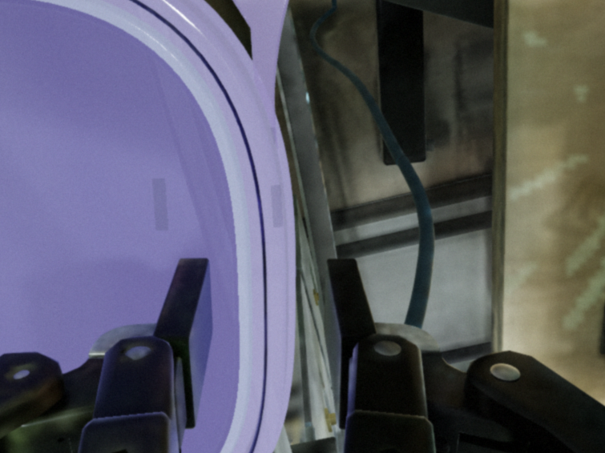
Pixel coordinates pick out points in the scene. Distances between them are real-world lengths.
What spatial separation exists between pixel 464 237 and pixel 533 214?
802 millimetres

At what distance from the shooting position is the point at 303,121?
0.237 metres

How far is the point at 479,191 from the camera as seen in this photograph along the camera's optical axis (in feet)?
3.664

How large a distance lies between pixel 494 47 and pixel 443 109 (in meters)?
0.736

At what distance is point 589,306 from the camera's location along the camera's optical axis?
1.278ft

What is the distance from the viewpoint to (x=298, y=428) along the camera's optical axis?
423 millimetres

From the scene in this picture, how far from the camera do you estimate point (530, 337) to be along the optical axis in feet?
1.305

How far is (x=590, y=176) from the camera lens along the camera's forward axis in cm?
35.6

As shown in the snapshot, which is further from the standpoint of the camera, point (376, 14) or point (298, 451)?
point (376, 14)

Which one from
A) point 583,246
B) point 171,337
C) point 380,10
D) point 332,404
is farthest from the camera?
point 380,10

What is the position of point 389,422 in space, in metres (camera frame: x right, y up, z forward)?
(0.012, -0.026, 0.083)

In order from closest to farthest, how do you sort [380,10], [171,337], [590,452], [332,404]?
[590,452] < [171,337] < [332,404] < [380,10]

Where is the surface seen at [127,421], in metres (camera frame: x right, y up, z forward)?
(-0.024, -0.026, 0.082)

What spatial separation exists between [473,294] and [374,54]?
497mm

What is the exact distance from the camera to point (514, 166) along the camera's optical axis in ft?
1.159

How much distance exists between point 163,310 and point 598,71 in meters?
0.297

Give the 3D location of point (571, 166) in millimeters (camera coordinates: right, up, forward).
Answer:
(152, 34, 354)

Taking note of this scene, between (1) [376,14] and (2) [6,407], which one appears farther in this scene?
(1) [376,14]

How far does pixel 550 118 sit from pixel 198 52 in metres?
0.269

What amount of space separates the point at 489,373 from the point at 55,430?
7.1 cm

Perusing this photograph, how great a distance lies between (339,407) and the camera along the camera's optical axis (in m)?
0.121

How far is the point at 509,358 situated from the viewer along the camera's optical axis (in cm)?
10.6

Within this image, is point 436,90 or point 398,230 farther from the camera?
point 398,230
